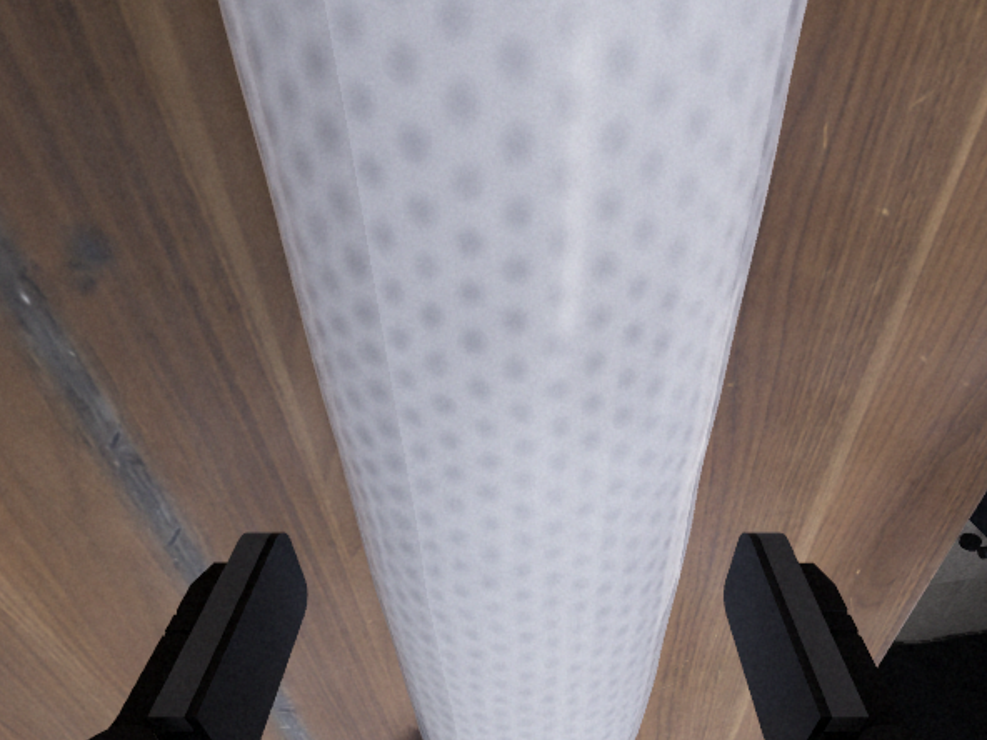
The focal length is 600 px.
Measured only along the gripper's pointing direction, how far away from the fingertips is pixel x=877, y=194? Approx. 6.7 inches.
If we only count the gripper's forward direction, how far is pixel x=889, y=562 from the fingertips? Approx. 7.4 inches.
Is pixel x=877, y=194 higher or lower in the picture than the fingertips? Higher.
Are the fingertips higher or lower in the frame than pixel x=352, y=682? Higher.
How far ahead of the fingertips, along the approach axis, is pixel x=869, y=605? Approx. 7.4 inches.
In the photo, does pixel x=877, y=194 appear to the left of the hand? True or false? False.
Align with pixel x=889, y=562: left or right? Right.
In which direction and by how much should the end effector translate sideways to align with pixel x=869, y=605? Right: 9.9 inches.
